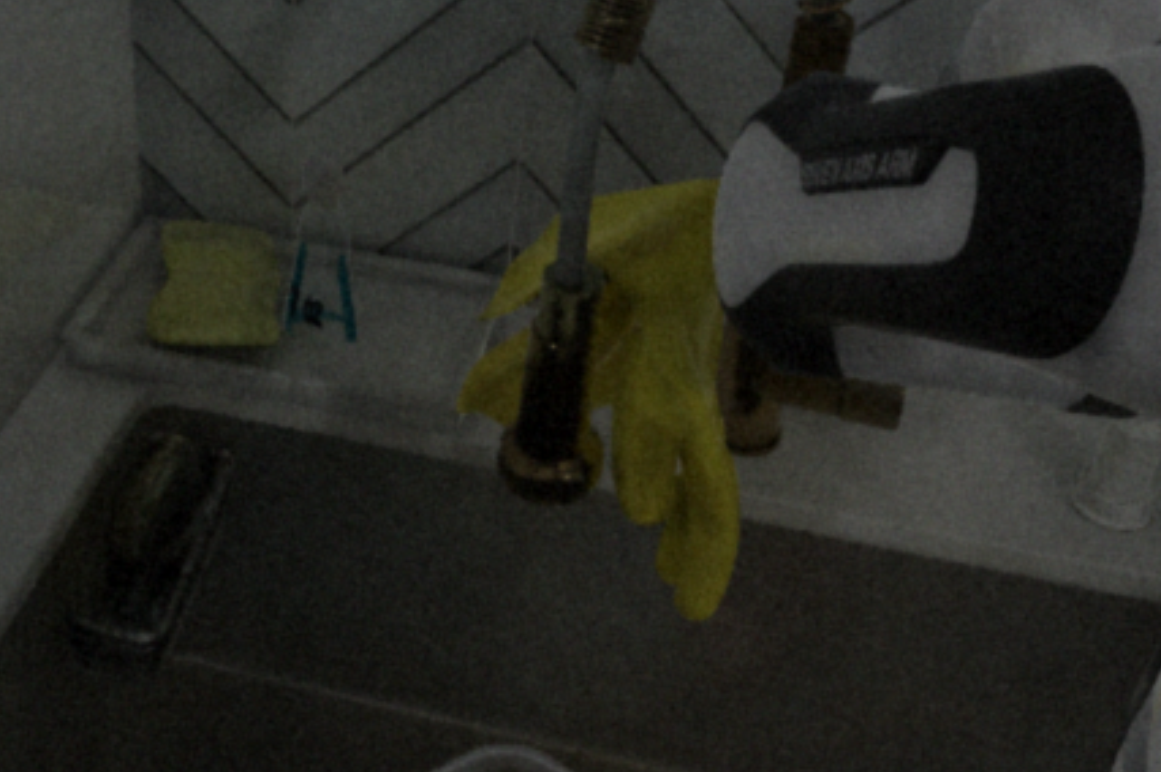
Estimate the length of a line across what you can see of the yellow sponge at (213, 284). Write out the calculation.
Real size: about 7.1 cm
Edge pixels: (165, 284), (279, 284)
Apparent size = 279 - 165 = 114 px
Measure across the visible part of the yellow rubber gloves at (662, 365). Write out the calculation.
Real size: about 20.7 cm
Edge pixels: (651, 187), (678, 611)
Apparent size = sqrt((678 - 651)^2 + (611 - 187)^2) = 425 px
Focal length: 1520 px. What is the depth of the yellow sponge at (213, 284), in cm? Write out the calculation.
Depth = focal length * real size / apparent size = 1520 * 7.1 / 114 = 94.7 cm
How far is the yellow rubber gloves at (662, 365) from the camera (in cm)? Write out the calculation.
Depth = focal length * real size / apparent size = 1520 * 20.7 / 425 = 74.0 cm
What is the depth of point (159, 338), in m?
0.91
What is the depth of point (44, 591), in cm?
82.0
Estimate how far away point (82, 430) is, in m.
0.88
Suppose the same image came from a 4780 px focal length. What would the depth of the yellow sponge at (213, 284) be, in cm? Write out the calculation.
Depth = focal length * real size / apparent size = 4780 * 7.1 / 114 = 297.7 cm
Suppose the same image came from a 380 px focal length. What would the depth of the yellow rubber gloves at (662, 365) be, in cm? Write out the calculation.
Depth = focal length * real size / apparent size = 380 * 20.7 / 425 = 18.5 cm
